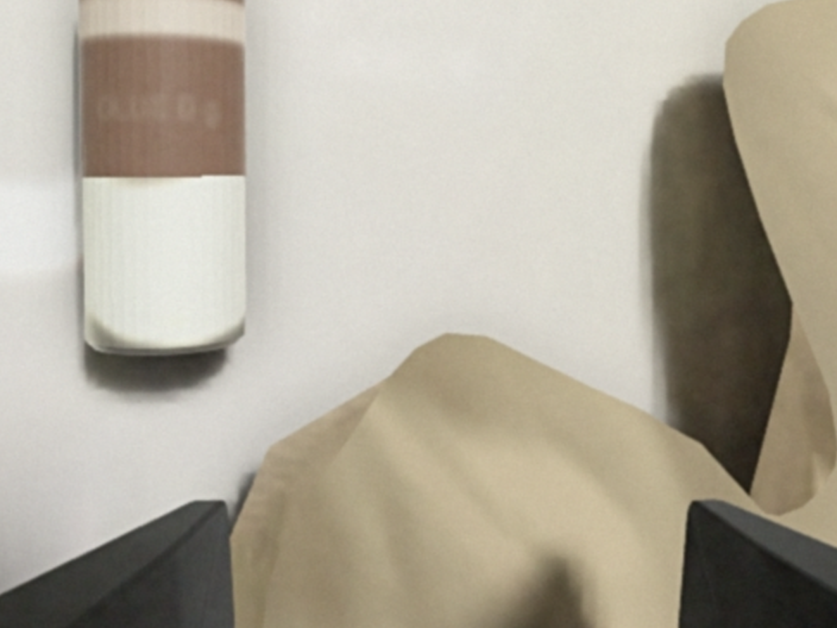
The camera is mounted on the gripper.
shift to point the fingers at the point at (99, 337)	Left by 4.2 centimeters and up by 0.4 centimeters.
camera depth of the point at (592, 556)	10.6 centimeters.
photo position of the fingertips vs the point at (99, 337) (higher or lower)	Lower.
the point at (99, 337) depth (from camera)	12.1 centimeters.
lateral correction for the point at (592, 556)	Right.
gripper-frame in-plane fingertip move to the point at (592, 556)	Right by 1.5 centimeters and down by 1.2 centimeters.
